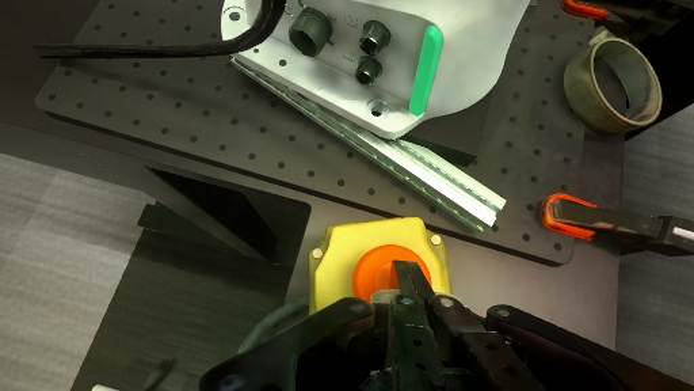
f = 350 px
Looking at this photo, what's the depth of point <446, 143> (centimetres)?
25.6 cm.

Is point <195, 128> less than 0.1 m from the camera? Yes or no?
No.

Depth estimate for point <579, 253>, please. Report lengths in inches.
11.3 in.

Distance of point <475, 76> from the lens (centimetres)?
23.9 cm.

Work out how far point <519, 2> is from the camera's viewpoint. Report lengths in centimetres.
19.4 cm.

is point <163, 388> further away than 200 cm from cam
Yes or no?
No.

